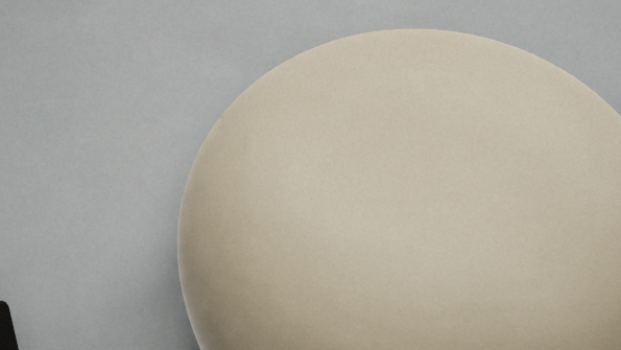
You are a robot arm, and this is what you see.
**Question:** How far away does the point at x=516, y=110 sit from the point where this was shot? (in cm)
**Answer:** 9.9 centimeters

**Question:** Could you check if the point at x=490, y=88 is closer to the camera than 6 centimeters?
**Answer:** No

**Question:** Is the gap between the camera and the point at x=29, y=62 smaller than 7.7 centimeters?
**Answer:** No

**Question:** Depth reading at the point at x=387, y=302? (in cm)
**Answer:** 8.4 centimeters

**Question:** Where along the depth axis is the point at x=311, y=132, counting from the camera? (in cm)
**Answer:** 9.7 centimeters

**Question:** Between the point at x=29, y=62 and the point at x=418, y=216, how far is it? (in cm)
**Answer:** 10.5 centimeters

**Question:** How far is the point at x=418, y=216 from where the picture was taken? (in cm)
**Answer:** 8.9 centimeters

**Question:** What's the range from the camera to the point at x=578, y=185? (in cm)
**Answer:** 9.2 centimeters

